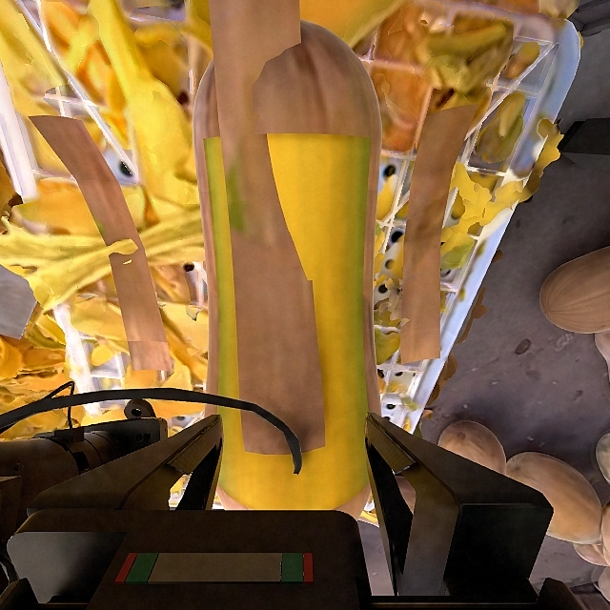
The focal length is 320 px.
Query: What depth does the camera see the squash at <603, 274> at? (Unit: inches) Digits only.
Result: 18.7
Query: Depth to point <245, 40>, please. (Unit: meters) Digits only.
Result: 0.133
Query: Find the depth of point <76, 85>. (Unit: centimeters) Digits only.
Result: 20.6
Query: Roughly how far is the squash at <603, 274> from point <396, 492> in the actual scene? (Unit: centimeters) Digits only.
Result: 53.7
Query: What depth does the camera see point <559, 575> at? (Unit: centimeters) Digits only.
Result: 104.1
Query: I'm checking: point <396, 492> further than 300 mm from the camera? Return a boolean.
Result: False
